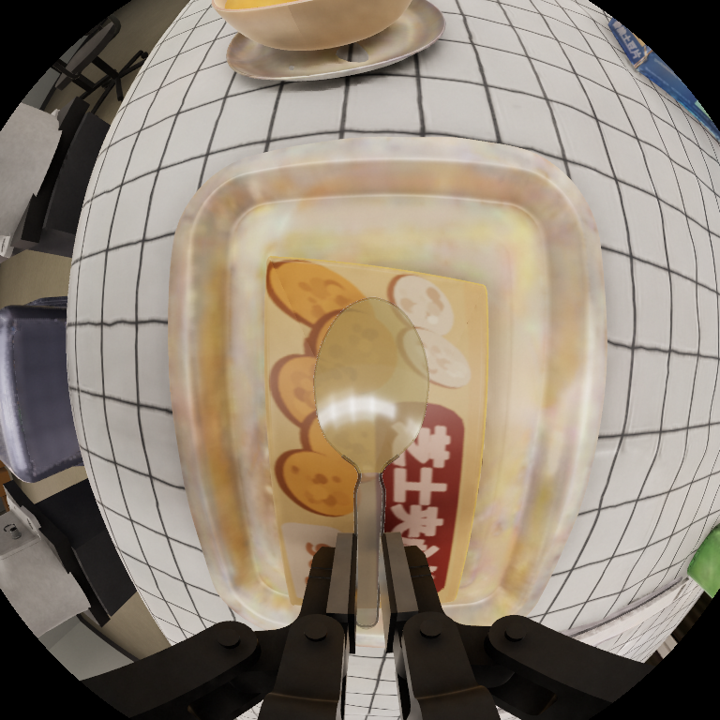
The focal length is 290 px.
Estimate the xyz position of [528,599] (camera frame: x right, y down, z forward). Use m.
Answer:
(0.093, 0.132, 0.105)

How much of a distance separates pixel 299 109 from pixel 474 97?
0.307ft

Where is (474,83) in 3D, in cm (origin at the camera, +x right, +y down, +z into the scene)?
(6.3, -15.3, 10.2)

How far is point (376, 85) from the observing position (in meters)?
0.107

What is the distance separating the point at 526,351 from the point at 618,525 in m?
0.144

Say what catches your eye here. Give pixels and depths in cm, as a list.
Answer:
- translucent spoon (371, 339): 7.6 cm

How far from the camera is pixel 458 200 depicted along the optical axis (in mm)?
108

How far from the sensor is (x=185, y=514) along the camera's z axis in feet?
0.453

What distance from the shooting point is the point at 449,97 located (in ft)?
0.343

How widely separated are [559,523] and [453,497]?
0.062 m

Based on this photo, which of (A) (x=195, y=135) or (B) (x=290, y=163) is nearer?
(B) (x=290, y=163)

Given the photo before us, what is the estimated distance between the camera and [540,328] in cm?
10.9

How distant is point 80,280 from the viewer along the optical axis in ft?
0.442

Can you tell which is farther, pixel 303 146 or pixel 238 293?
pixel 238 293

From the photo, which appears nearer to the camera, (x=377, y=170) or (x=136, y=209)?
(x=377, y=170)

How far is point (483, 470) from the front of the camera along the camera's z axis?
4.55 inches

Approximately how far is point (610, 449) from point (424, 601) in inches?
5.09

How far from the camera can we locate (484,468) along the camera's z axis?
0.379 feet
